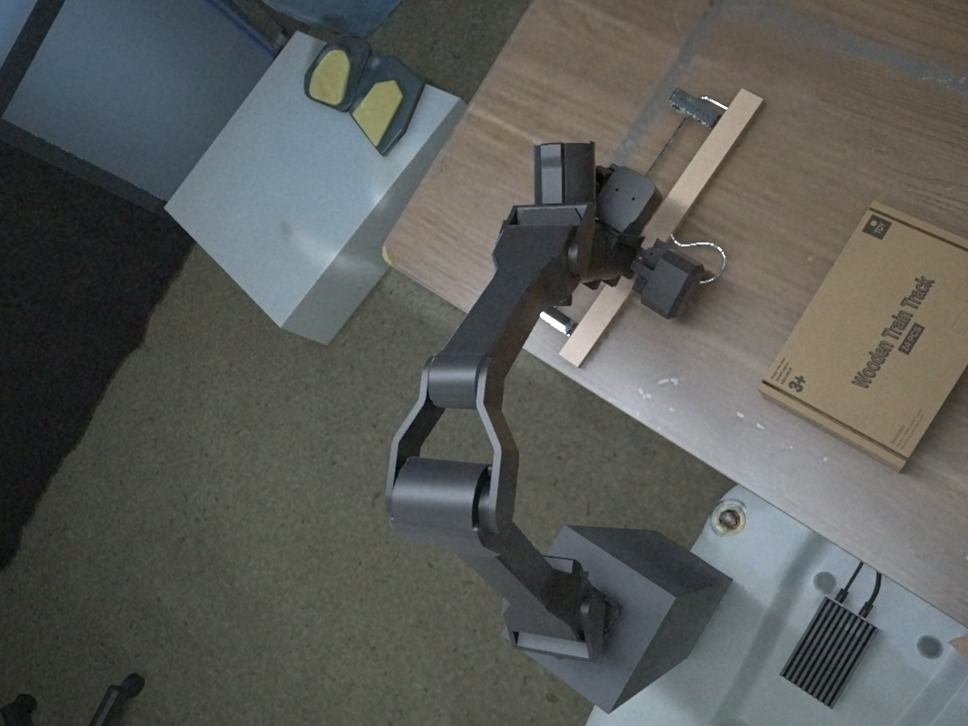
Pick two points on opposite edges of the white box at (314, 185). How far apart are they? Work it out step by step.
Physical size ≈ 63.2 cm
Opposite edges: (240, 286), (405, 65)
Size in the image = √((405 − 240)² + (286 − 65)²) = 276 px
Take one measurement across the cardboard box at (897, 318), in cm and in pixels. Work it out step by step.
Physical size ≈ 21.7 cm
Opposite edges: (826, 433), (951, 232)
Size in the image = √((951 − 826)² + (433 − 232)²) = 237 px
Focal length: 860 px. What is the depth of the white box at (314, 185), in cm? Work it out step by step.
Distance = focal length × physical size / size in the image = 860 × 63.2 / 276 = 196.9 cm
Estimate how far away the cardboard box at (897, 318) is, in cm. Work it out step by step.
Distance = focal length × physical size / size in the image = 860 × 21.7 / 237 = 78.7 cm
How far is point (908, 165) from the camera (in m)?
0.878
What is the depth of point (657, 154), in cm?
98.4
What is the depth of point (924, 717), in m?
1.210
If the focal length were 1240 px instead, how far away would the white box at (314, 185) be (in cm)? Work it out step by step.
Distance = focal length × physical size / size in the image = 1240 × 63.2 / 276 = 283.9 cm
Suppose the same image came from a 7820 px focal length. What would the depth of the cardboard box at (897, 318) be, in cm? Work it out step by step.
Distance = focal length × physical size / size in the image = 7820 × 21.7 / 237 = 716.0 cm
